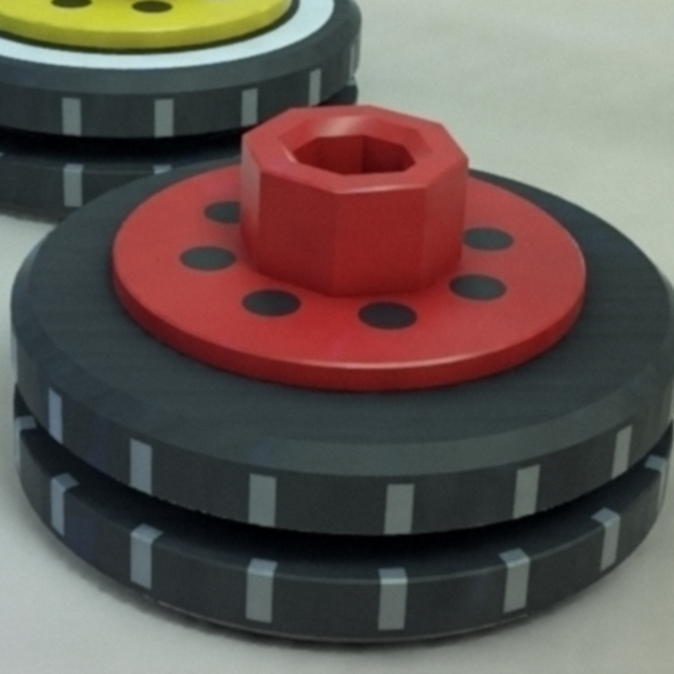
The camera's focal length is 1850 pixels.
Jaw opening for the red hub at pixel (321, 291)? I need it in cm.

about 5.0 cm

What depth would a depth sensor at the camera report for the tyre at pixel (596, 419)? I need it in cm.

about 17.6 cm

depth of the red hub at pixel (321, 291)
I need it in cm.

about 18.7 cm

